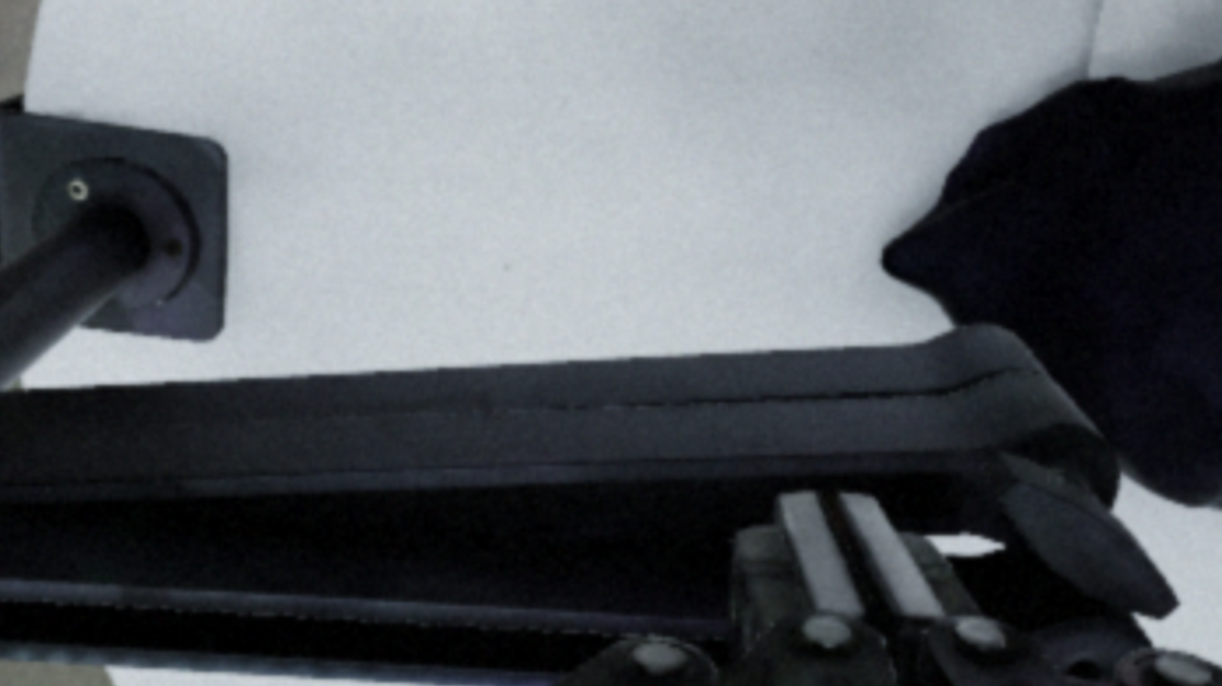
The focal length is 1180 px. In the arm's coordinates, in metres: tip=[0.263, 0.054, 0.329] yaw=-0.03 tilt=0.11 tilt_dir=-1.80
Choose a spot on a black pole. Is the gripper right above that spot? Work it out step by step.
Black pole: at (92, 225)
Going straight down, the gripper lands at: (700, 144)
Offset right in the image ≈ -0.200 m
Offset up in the image ≈ -0.024 m
Image right, in the arm's axes = (cos(yaw), sin(yaw)) = (cos(-0.03), sin(-0.03)) = (1.000, -0.030)
Image up, in the arm's axes = (-sin(yaw), cos(yaw)) = (0.030, 1.000)
Move = offset right * image right + offset up * image up = -0.200 * (1.000, -0.030) + (-0.024) * (0.030, 1.000) = (-0.201, -0.018) m
Target = tip + move = (0.263, 0.054) + (-0.201, -0.018) = (0.062, 0.036) m
Distance to move = sqrt((-0.201)^2 + (-0.018)^2) = 0.202 m
Lined up (within 0.02 m)? 0.202 >= 0.02, so no
